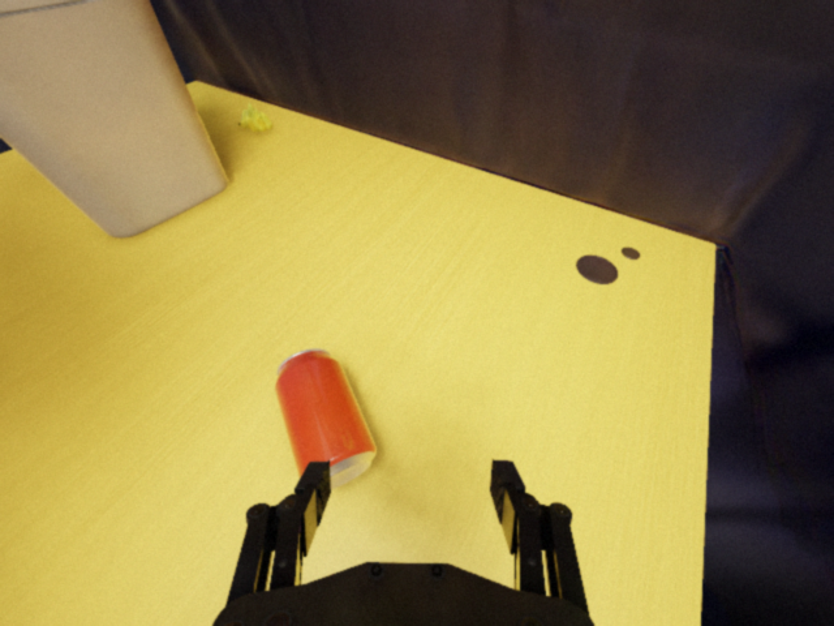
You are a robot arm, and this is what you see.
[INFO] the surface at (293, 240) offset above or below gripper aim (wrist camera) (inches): 4 up
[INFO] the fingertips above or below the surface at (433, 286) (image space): below
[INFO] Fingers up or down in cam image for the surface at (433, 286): up
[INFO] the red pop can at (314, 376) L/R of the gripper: left
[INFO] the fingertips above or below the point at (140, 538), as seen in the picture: above
